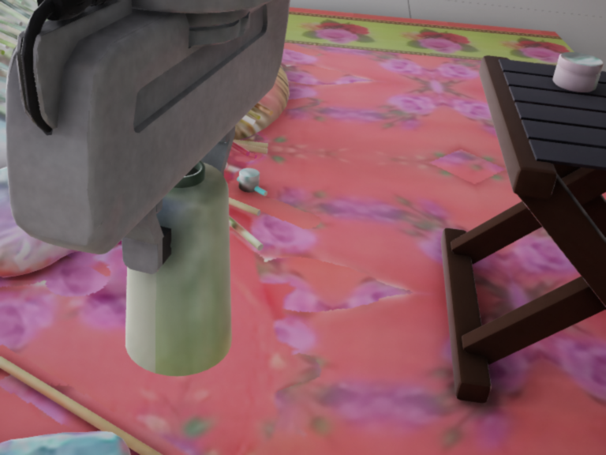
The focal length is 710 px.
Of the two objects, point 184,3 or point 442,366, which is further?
point 442,366

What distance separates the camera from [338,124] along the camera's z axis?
1162 millimetres

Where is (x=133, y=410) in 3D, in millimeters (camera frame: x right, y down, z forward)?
(-145, 156, 611)

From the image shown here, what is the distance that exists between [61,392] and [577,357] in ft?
1.632

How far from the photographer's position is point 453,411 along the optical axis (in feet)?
2.109

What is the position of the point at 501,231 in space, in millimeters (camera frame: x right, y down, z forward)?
(221, 5, 797)

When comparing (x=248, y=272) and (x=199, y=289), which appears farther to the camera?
(x=248, y=272)

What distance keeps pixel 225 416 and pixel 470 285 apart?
12.16 inches

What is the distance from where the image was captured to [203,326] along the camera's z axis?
365mm

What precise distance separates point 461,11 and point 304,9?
1.397 ft

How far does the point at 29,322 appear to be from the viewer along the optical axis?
0.693m

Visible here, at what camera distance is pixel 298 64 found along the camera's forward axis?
1.391 meters

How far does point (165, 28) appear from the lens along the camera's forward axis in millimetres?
259

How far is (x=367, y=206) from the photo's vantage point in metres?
0.943

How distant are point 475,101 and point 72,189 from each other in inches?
45.56

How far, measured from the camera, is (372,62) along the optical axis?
1.438 meters

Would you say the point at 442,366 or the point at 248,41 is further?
the point at 442,366
